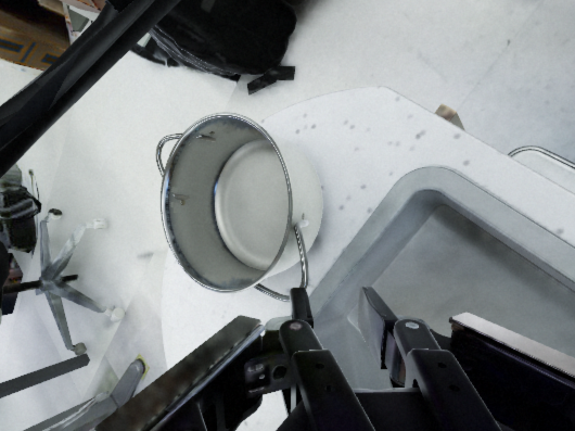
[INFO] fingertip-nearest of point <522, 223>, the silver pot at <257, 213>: point <522, 223>
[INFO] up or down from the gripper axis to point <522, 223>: up
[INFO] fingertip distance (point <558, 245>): 13.1 cm
